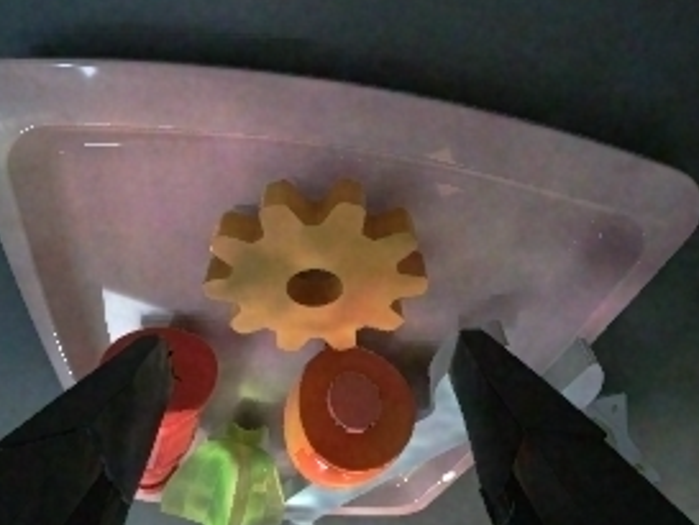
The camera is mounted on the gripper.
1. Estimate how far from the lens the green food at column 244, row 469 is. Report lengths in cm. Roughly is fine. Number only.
16
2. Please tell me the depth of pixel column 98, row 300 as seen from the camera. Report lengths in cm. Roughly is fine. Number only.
13
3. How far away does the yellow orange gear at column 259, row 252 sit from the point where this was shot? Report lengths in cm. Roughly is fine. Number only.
10
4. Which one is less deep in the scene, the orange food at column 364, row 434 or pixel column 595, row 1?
pixel column 595, row 1
